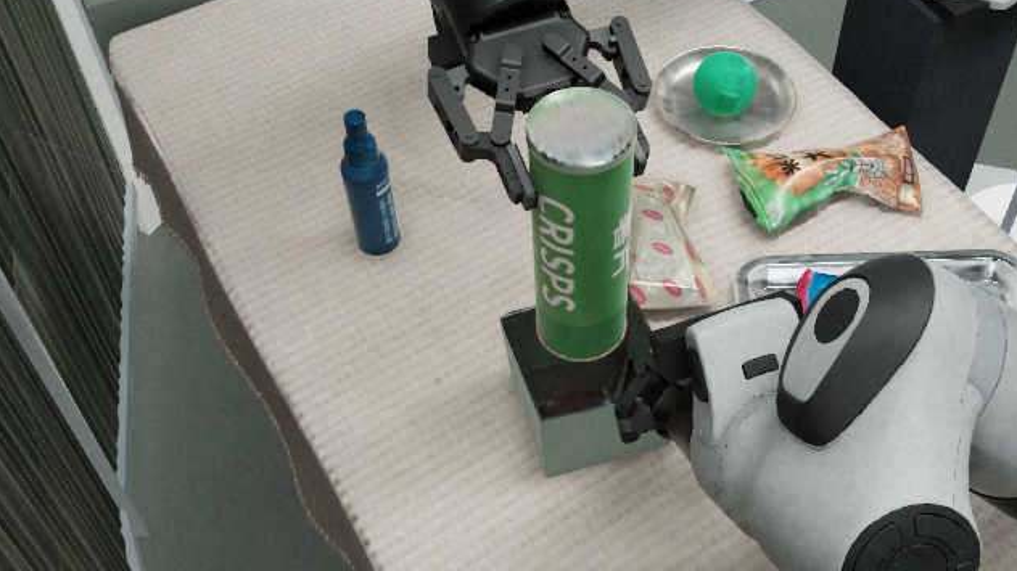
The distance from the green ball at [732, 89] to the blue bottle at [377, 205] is 35.2 cm.
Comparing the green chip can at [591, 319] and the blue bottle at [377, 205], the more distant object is the blue bottle.
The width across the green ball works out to 6.0 cm.
